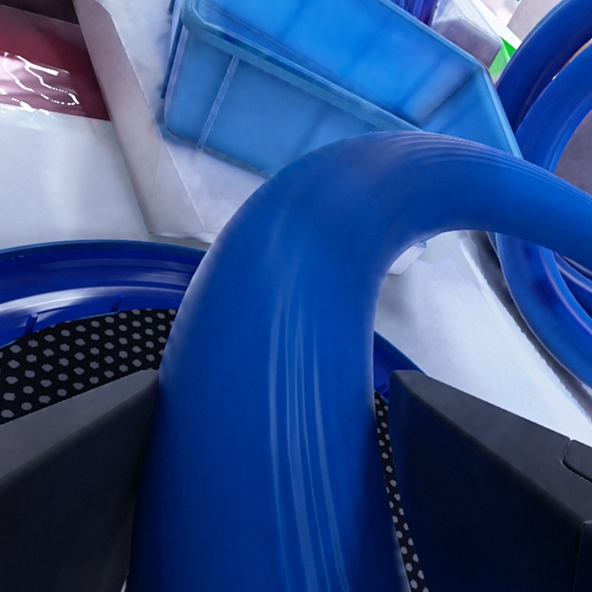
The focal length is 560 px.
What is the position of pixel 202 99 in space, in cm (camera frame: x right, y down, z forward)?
(-4.1, -8.7, 24.7)

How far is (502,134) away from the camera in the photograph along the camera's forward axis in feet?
1.061

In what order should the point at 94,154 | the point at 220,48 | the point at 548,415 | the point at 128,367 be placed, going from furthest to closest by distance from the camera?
the point at 548,415, the point at 94,154, the point at 220,48, the point at 128,367

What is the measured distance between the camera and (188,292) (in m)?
0.097

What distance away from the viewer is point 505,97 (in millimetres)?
444

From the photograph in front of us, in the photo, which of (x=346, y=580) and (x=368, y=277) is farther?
(x=368, y=277)

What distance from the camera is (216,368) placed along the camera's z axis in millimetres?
77

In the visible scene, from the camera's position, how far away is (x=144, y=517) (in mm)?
68

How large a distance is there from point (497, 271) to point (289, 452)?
15.90 inches

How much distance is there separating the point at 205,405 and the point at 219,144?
218 millimetres

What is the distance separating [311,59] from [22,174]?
0.195m

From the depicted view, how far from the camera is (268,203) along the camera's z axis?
0.357 ft

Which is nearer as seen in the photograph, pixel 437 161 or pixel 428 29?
pixel 437 161

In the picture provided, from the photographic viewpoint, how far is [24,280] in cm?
20.7

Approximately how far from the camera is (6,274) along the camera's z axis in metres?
0.201

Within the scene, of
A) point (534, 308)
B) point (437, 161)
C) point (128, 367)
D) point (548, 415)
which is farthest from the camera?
point (534, 308)

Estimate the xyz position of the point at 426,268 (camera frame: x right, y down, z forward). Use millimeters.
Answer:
(89, -19, 381)

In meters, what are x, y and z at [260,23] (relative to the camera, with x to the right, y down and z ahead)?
(-0.021, -0.163, 0.334)

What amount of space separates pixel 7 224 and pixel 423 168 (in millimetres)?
169

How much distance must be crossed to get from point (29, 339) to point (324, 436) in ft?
0.462

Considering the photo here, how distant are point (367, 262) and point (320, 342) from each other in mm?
30

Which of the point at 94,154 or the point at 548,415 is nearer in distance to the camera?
the point at 94,154

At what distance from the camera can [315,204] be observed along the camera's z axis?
10.9 centimetres
